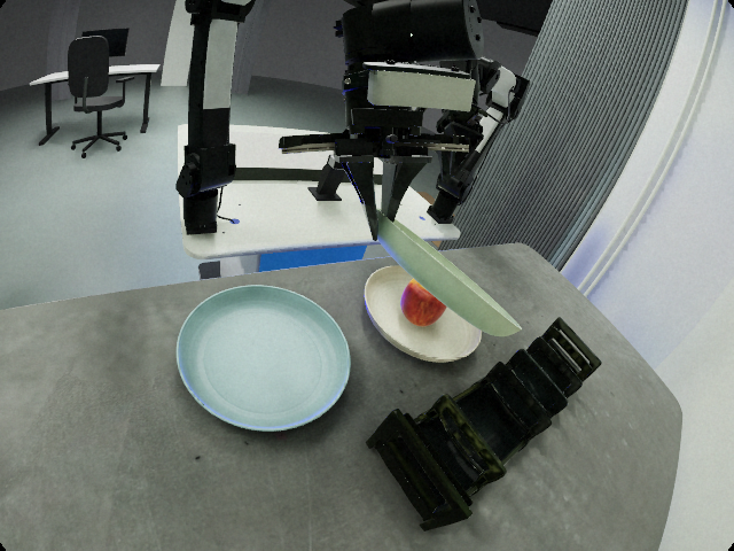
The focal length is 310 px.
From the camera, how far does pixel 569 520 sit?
0.256 meters

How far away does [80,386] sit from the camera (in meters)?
0.220

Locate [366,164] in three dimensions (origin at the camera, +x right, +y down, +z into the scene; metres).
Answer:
(0.000, -0.085, 0.230)

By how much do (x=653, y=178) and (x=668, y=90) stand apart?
45.7cm

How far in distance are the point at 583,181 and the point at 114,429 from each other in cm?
192.4

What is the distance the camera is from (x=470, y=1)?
0.157 metres

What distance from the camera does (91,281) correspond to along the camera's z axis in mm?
1095

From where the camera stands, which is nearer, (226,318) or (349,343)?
(226,318)

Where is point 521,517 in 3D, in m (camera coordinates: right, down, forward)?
(0.181, 0.284, 0.258)

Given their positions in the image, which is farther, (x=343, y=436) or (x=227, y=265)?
(x=227, y=265)

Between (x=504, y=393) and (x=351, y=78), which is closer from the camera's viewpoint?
(x=351, y=78)

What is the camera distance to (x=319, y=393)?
0.328m

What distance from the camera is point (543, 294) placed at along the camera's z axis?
0.701 m

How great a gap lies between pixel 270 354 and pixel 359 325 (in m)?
0.139

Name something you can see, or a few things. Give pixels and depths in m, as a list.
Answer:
- green plate (422, 263): 0.235 m
- black plate rack (444, 454): 0.302 m
- blue plate (236, 361): 0.323 m

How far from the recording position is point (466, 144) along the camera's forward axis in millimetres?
266

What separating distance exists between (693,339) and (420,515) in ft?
4.665

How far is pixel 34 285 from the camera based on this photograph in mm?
913
